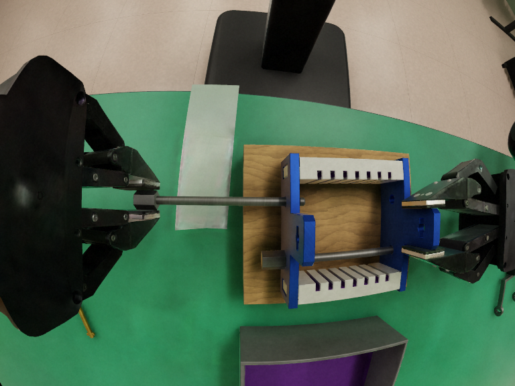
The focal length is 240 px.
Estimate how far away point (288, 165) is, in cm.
15.3
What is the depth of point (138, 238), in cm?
12.8
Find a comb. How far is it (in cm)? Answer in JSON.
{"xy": [388, 171], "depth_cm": 15.3}
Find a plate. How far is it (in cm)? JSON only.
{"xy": [296, 234], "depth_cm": 13.1}
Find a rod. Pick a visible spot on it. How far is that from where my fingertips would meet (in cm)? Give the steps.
Where the fingertips would meet: at (142, 200), depth ≈ 16.1 cm
Rod: at (152, 198), depth ≈ 15.2 cm
Forward = object depth - fingertip depth = 15.2 - 16.1 = -0.9 cm
Right of the fingertips ≈ 1.2 cm
Down from the fingertips ≈ -0.1 cm
Distance = sqrt(forward^2 + right^2 + down^2) = sqrt((-0.9)^2 + 1.2^2 + (-0.1)^2) = 1.5 cm
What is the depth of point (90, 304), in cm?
20.3
